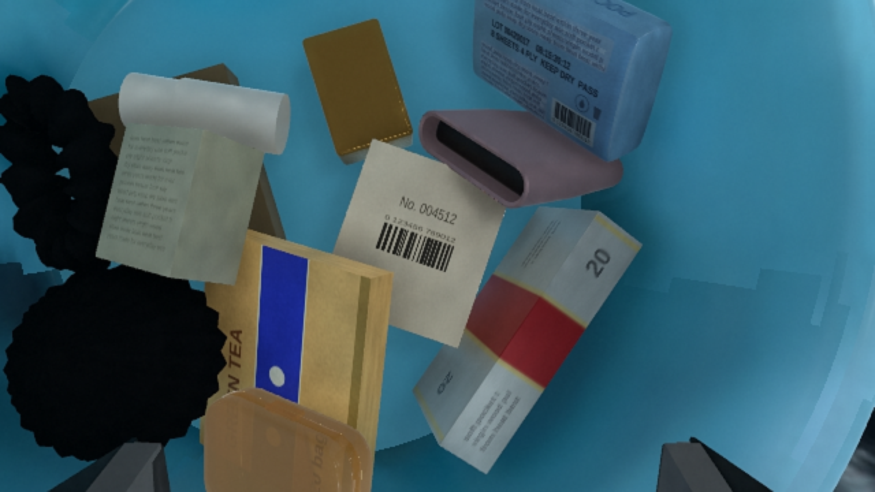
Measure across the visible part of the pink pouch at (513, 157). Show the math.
True size ≈ 6.1 cm
Opposite edges: (426, 112), (583, 194)
Size in the image = √((583 − 426)² + (194 − 112)²) = 177 px
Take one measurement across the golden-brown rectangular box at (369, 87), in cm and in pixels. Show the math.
True size ≈ 3.0 cm
Opposite edges: (321, 103), (397, 79)
Size in the image = √((397 − 321)² + (103 − 79)²) = 80 px
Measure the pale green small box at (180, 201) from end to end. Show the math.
True size ≈ 4.7 cm
Opposite edges: (163, 275), (198, 128)
Size in the image = √((198 − 163)² + (275 − 128)²) = 151 px
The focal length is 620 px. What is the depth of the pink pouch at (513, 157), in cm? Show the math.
Depth = focal length × true size / size in the image = 620 × 6.1 / 177 = 21.4 cm
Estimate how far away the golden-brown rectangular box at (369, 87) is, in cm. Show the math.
Depth = focal length × true size / size in the image = 620 × 3.0 / 80 = 23.2 cm
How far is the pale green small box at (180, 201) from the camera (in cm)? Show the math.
Depth = focal length × true size / size in the image = 620 × 4.7 / 151 = 19.3 cm
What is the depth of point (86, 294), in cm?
19.2
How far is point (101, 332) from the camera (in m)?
0.183
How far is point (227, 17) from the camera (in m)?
0.252
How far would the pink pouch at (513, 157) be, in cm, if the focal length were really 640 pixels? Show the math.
Depth = focal length × true size / size in the image = 640 × 6.1 / 177 = 22.1 cm
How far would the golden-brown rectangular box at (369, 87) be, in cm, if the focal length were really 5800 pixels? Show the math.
Depth = focal length × true size / size in the image = 5800 × 3.0 / 80 = 217.5 cm
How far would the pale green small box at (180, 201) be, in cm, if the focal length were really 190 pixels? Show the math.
Depth = focal length × true size / size in the image = 190 × 4.7 / 151 = 5.9 cm
